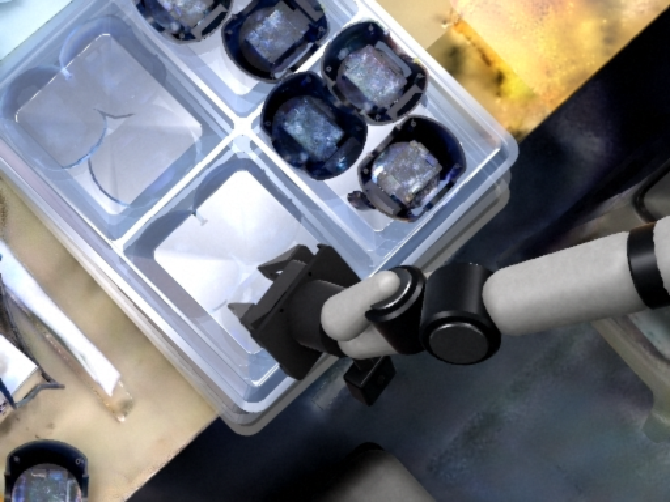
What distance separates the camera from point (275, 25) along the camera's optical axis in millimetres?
1830

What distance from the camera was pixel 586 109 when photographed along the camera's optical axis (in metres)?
2.77

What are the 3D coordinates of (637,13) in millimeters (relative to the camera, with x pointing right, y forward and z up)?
(316, 2001, 248)

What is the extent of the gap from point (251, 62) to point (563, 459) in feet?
3.38

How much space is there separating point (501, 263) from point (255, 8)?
0.93 metres

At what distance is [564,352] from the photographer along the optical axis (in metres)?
2.70

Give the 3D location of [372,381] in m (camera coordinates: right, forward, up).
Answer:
(0.032, 1.642, -0.111)

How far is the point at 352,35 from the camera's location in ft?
6.05

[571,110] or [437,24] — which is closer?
[437,24]

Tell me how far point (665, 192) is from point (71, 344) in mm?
785

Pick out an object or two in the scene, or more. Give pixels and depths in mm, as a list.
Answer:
- housing (361, 68): 1831 mm
- white strip (51, 317): 1878 mm
- black cable (4, 391): 1566 mm

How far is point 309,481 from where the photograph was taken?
8.619 feet

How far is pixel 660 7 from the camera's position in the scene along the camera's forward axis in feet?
6.58

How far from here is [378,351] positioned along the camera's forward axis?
1.56 metres

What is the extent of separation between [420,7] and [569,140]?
0.82 m

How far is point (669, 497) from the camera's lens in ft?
8.77

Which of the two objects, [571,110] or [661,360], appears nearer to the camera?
[661,360]

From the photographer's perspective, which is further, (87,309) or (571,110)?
(571,110)
